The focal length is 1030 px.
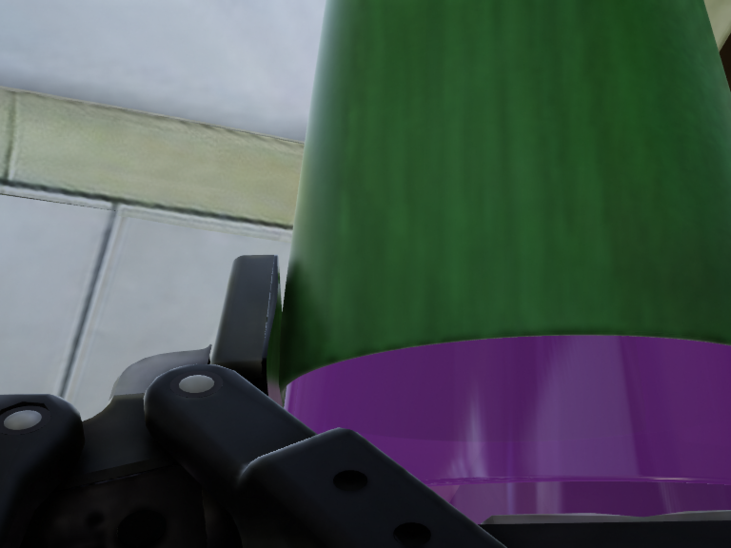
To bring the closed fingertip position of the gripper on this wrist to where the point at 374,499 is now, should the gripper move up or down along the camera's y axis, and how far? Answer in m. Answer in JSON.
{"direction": "down", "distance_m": 0.018}

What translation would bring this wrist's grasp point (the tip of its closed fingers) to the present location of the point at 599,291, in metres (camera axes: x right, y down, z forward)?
(0.004, 0.000, -0.050)

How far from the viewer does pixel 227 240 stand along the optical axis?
0.314 meters

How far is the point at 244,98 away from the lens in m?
0.316

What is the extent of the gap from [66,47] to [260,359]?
20.0 centimetres

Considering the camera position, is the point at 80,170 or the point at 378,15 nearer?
the point at 378,15

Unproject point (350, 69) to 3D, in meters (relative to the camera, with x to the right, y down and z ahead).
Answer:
(-0.002, -0.029, 0.149)

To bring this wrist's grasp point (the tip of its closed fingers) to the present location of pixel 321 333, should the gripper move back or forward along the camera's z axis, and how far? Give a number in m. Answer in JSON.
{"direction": "back", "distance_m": 0.036}

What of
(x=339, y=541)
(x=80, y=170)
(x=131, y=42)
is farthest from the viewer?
(x=131, y=42)

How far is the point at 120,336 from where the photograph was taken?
323 mm

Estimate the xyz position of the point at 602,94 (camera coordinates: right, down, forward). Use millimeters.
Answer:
(30, -23, 133)

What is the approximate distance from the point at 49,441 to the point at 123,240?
0.665ft

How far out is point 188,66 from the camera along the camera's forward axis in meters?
0.314

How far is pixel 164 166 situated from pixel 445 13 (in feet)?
0.556

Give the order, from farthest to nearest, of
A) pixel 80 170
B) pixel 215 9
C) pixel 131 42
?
1. pixel 215 9
2. pixel 131 42
3. pixel 80 170

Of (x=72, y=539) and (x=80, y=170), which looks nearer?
(x=72, y=539)

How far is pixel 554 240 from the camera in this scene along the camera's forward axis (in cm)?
12.3

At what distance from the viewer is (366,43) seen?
14.8cm

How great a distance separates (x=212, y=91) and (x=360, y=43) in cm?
16.9

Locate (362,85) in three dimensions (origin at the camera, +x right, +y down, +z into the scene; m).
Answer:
(0.000, -0.027, 0.145)

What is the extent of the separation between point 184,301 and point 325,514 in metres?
0.243

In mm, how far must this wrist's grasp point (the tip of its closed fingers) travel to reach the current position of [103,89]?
168

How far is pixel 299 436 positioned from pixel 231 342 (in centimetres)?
2.6

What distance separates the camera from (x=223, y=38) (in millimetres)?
336

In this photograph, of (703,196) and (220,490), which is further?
(703,196)

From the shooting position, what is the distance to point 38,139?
0.918 ft

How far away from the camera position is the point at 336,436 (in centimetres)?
9.7
